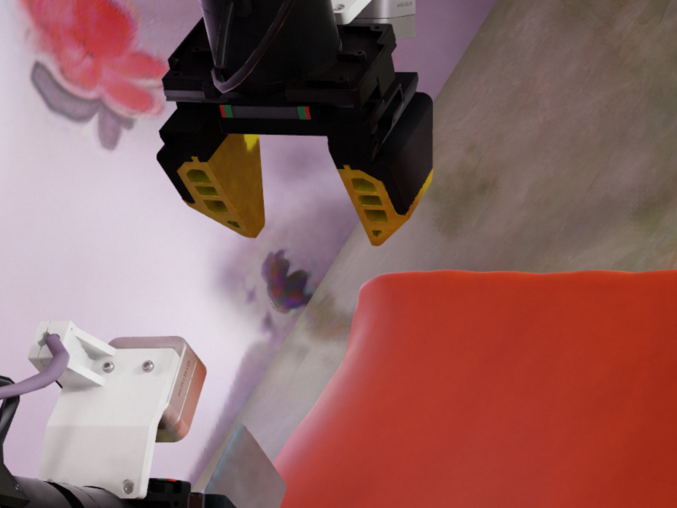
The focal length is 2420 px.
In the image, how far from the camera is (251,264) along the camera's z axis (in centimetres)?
155.4

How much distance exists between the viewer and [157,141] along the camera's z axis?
1526 millimetres

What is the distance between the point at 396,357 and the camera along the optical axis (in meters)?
1.379

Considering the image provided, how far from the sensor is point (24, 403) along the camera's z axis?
4.806ft

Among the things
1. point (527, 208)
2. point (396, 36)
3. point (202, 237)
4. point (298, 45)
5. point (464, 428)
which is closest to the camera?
point (298, 45)

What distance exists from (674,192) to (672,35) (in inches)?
6.29

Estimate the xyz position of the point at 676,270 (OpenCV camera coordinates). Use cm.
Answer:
(17.0, 0.8, 121.7)

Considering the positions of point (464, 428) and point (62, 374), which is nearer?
point (62, 374)

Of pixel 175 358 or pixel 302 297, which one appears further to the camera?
pixel 302 297

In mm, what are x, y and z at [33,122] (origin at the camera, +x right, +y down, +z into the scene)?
(-187, -81, 1483)

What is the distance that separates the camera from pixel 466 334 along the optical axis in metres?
1.337

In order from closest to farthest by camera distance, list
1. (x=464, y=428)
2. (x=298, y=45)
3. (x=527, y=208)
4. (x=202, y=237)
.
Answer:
(x=298, y=45)
(x=464, y=428)
(x=527, y=208)
(x=202, y=237)

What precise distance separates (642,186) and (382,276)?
7.16 inches

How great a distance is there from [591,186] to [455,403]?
0.165 meters

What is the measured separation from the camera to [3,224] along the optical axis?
1467 mm

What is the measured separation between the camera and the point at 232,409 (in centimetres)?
153.8

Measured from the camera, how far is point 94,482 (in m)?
1.044

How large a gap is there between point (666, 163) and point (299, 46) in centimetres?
34.9

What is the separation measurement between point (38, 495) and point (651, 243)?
1.454 ft

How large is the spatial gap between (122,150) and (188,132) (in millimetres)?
426

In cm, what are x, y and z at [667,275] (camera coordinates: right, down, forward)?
(16.6, 1.1, 121.7)

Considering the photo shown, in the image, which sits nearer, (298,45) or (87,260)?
(298,45)

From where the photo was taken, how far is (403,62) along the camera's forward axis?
1627 millimetres
